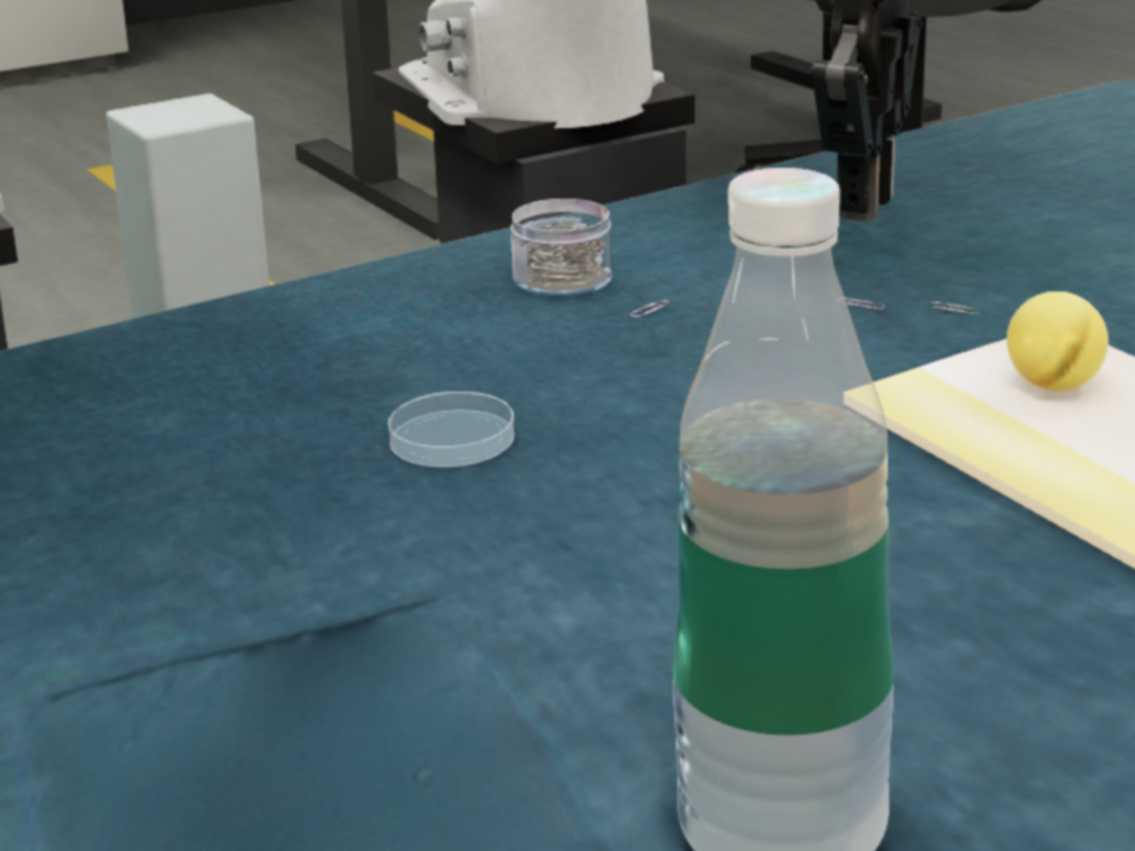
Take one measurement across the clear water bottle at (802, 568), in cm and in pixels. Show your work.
True size ≈ 6.2 cm
Edge pixels: (678, 568), (887, 568)
Size in the image = 887 - 678 = 209 px
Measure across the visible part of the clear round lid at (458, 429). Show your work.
True size ≈ 6.2 cm
Edge pixels: (389, 429), (513, 429)
Size in the image = 513 - 389 = 124 px
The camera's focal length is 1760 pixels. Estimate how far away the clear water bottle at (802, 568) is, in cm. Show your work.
Distance from the camera = focal length * true size / size in the image = 1760 * 6.2 / 209 = 52.2 cm
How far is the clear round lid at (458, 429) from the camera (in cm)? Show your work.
Distance from the camera = focal length * true size / size in the image = 1760 * 6.2 / 124 = 88.0 cm
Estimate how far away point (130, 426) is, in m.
0.854
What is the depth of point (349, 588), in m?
0.715
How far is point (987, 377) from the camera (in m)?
0.886
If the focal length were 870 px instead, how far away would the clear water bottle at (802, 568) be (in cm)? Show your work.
Distance from the camera = focal length * true size / size in the image = 870 * 6.2 / 209 = 25.8 cm
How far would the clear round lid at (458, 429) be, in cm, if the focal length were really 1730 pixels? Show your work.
Distance from the camera = focal length * true size / size in the image = 1730 * 6.2 / 124 = 86.5 cm
